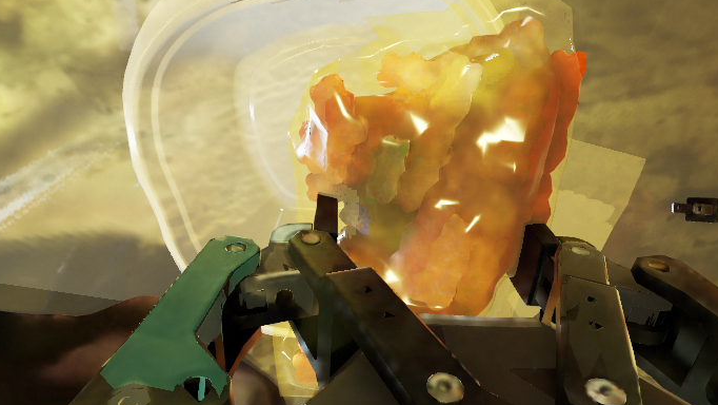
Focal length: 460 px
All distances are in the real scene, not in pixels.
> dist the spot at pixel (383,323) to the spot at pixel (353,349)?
Looks like 0.9 inches.
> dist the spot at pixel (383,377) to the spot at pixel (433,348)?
Looks like 0.4 inches.
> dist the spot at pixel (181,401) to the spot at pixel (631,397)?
Looks like 2.8 inches.
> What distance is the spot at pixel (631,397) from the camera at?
2.9 inches or so.
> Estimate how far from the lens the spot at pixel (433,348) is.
Somewhere near 3.1 inches.
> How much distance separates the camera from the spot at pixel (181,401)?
The camera is 2.8 inches from the spot at pixel (181,401).
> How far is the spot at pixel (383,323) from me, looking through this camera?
3.3 inches.
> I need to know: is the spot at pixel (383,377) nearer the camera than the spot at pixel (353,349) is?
Yes
